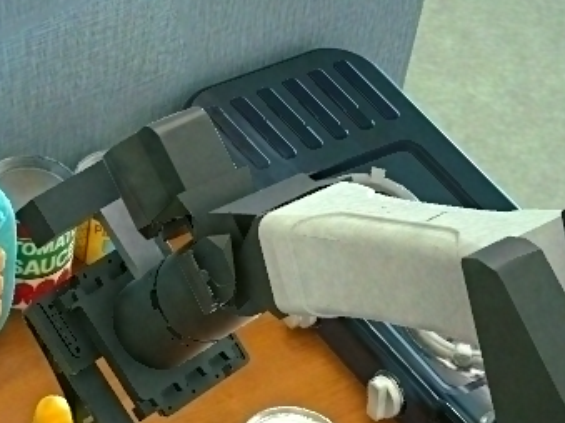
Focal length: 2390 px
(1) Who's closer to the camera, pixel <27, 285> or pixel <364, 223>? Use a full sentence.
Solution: Out of pixel <27, 285> and pixel <364, 223>, closest to the camera is pixel <364, 223>.
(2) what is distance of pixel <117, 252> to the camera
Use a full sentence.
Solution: Pixel <117, 252> appears at a camera distance of 1.42 m.
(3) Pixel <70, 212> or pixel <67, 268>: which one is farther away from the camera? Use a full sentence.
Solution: In terms of distance to the camera, between pixel <70, 212> and pixel <67, 268> the larger belongs to pixel <67, 268>.
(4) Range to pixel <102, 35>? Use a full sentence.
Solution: Along the camera's viewing axis, pixel <102, 35> is 1.66 m out.
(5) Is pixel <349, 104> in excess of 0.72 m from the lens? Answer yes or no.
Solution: yes
